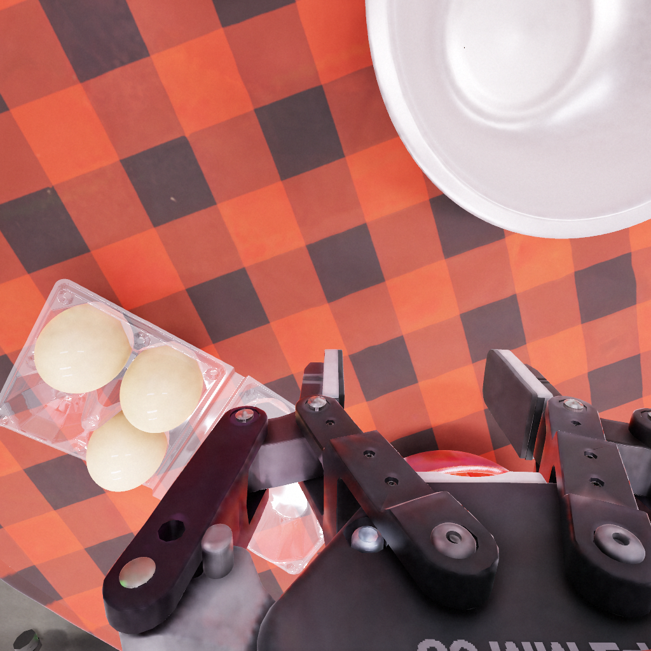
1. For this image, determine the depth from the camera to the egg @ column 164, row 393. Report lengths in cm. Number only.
23.9
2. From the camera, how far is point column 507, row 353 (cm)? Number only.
15.8
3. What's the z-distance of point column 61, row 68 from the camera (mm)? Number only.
235
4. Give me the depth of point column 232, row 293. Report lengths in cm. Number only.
28.7
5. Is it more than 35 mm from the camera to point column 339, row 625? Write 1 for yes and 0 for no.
1
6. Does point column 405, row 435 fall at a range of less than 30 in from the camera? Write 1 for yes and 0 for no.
1
